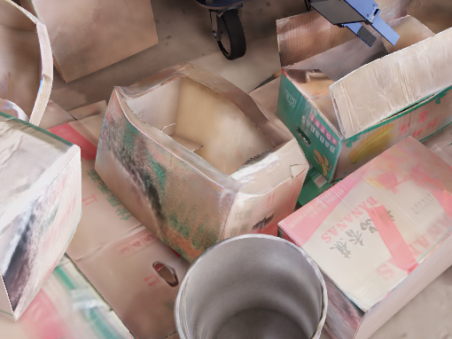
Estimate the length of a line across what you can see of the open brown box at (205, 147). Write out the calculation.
Actual size ≈ 40.1 cm
Edges: (144, 227), (247, 94)
Apparent size = sqrt((247 - 144)^2 + (227 - 94)^2) = 168 px
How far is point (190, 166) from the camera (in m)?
1.48
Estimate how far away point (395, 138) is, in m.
1.79
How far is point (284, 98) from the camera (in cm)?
183.5
